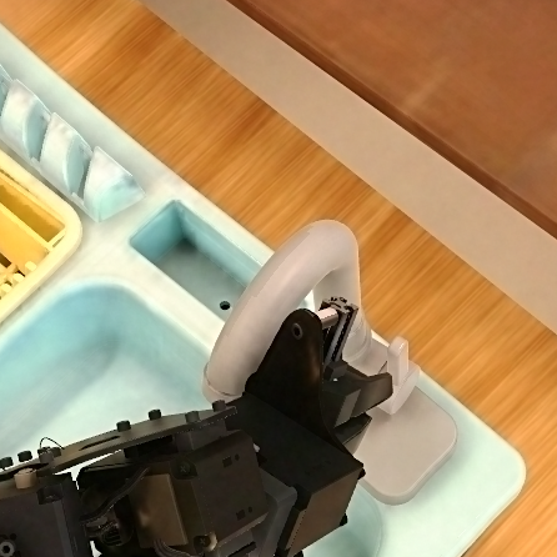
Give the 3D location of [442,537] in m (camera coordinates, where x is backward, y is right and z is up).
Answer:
(-0.644, 0.074, -0.116)

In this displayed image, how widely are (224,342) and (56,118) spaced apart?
255 millimetres

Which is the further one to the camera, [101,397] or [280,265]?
[101,397]

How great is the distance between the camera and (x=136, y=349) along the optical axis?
751 mm

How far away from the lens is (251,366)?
52.8 cm

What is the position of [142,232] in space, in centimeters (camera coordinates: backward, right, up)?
(-73.3, -6.9, 2.3)

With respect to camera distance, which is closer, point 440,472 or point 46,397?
point 440,472

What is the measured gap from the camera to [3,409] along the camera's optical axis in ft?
2.401

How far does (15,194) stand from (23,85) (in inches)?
2.26

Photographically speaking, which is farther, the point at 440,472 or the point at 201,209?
the point at 201,209

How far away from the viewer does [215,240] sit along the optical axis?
73.6cm

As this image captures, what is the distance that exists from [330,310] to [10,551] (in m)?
0.152

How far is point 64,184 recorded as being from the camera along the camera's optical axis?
732 mm

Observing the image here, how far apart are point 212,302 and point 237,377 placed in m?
0.222

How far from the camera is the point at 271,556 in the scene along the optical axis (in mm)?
465

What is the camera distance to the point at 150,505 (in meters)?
0.428

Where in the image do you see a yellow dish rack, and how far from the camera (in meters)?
[30, 236], 0.725 meters

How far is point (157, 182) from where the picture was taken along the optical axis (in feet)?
2.426
